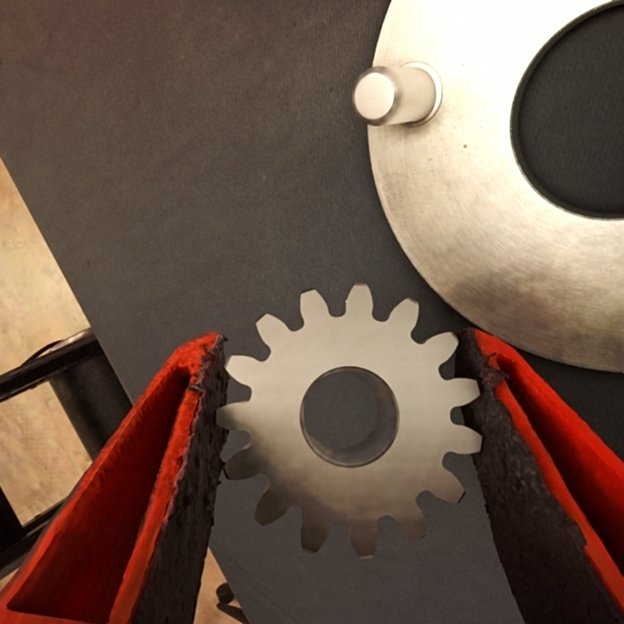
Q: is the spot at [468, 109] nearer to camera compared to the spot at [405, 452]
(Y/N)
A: N.
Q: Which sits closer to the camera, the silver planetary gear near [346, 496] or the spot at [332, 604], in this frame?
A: That's the silver planetary gear near [346, 496].
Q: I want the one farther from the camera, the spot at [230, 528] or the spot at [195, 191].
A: I'd go with the spot at [230, 528].
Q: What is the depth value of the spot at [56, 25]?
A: It's 23.9 cm away.
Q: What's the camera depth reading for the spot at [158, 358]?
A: Estimated at 28.2 cm.
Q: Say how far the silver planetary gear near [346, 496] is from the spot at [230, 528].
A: Approximately 24.3 cm.
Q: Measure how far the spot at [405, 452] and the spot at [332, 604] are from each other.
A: It comes to 22.8 cm.
